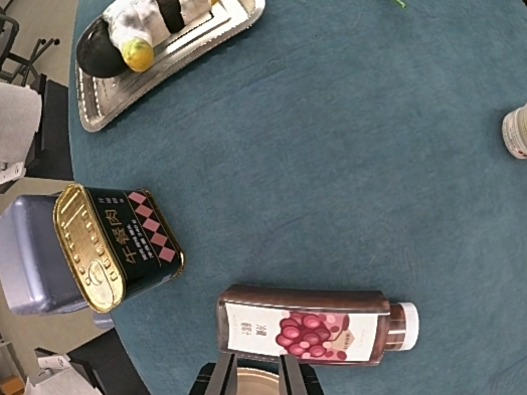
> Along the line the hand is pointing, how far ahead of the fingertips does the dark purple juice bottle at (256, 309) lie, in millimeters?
83 millimeters
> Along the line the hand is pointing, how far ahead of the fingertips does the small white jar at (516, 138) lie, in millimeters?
44 millimeters
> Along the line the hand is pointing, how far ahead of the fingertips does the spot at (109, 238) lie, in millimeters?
58 millimeters
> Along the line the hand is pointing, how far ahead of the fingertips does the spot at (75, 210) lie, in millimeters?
60 millimeters
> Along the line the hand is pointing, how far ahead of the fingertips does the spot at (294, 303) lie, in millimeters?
81 millimeters
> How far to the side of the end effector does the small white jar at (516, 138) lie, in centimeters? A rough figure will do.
24 centimeters to the right
